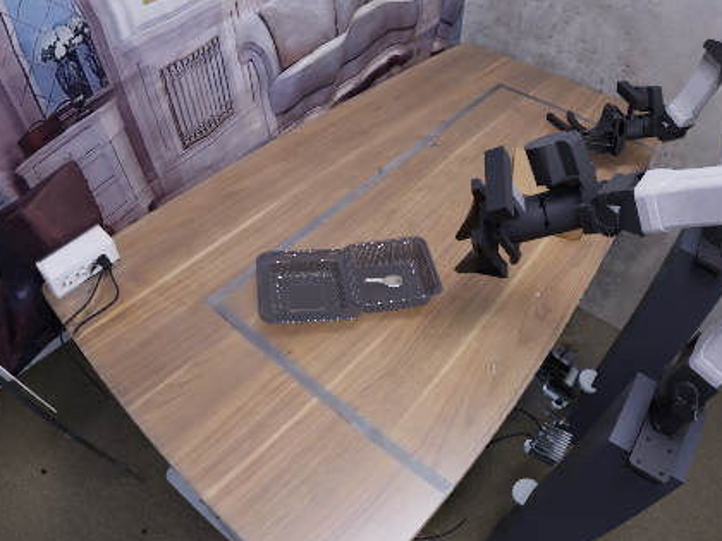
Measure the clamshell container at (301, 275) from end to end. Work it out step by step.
Real size ≈ 27.8 cm
Opposite edges: (258, 292), (437, 271)
Size in pixels = √((437 − 258)² + (292 − 271)²) = 180 px
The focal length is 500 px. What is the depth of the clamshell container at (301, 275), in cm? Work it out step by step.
Depth = focal length × real size / size in pixels = 500 × 27.8 / 180 = 77.2 cm
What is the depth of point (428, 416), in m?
0.634
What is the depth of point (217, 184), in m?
1.011
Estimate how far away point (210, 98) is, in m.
0.944
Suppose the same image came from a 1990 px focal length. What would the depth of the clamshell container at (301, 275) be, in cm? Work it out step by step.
Depth = focal length × real size / size in pixels = 1990 × 27.8 / 180 = 307.3 cm
